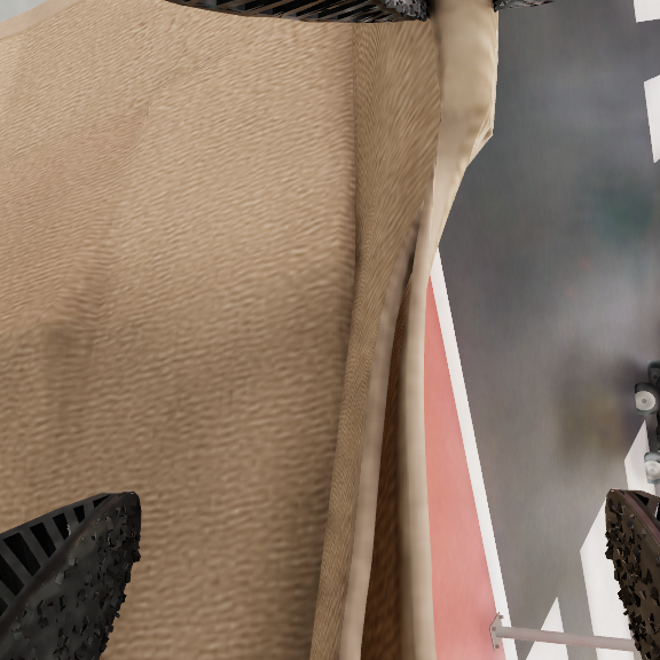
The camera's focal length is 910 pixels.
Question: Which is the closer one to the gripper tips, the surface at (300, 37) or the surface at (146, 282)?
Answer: The nearer one: the surface at (146, 282).

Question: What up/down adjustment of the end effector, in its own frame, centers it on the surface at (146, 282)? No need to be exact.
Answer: Move 2 centimeters down.

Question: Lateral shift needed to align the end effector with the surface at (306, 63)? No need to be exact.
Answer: 3 centimeters to the left.

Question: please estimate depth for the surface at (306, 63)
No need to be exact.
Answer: Somewhere near 27 centimeters.

